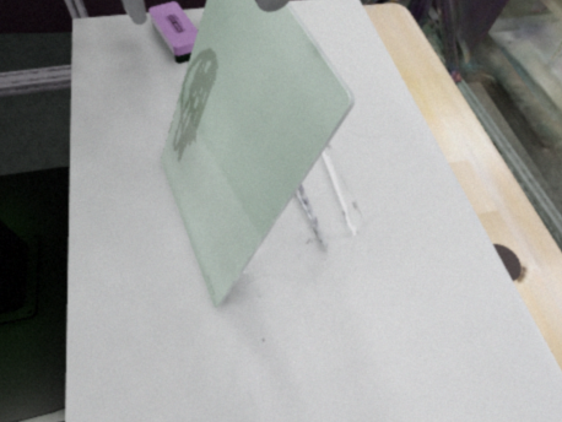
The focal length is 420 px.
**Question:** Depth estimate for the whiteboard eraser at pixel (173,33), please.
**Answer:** Around 25.3 in

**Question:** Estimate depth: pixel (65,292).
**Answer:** Around 33.3 in

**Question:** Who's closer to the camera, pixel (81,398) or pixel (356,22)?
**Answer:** Pixel (81,398)

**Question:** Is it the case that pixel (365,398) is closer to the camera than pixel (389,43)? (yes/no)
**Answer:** Yes

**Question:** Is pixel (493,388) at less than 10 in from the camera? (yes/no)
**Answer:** No

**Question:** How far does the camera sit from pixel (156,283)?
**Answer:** Around 18.8 in

